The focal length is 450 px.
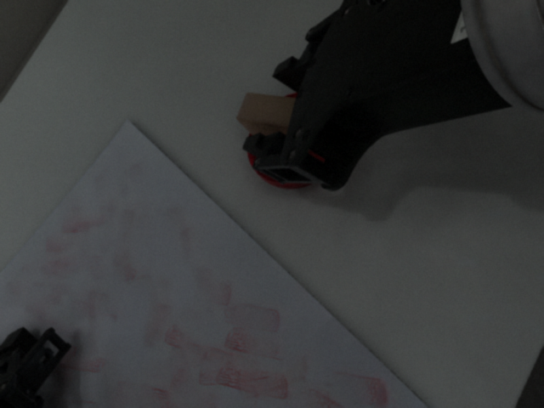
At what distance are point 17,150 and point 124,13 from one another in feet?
0.533

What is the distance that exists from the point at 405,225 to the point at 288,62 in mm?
107

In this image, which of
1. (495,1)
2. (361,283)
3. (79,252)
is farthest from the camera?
(79,252)

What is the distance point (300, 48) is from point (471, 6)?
219mm

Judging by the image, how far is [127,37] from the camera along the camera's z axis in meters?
0.402

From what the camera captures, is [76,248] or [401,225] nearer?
[401,225]

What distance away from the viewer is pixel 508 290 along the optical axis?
0.205 meters

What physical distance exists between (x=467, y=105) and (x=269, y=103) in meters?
0.132

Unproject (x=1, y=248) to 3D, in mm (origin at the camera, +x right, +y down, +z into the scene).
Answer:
(-226, 37, 372)

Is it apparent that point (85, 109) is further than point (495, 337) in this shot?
Yes

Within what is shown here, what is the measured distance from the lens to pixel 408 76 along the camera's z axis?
132 millimetres

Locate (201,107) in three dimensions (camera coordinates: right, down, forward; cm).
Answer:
(-5.2, -7.2, 33.1)

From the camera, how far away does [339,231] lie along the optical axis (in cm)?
25.0

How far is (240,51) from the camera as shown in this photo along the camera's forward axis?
0.335 metres

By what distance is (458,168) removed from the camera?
23.5cm

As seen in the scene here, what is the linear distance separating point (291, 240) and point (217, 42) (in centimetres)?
18.1

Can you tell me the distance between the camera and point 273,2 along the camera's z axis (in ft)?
1.111

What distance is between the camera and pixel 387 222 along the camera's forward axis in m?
0.241

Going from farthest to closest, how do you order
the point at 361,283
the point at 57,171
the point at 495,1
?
the point at 57,171 → the point at 361,283 → the point at 495,1

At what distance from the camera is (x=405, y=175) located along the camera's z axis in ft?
0.805

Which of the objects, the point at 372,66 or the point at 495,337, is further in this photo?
the point at 495,337

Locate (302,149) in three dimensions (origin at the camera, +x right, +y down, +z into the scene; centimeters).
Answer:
(1.2, -2.1, 17.3)

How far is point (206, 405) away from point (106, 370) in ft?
0.256
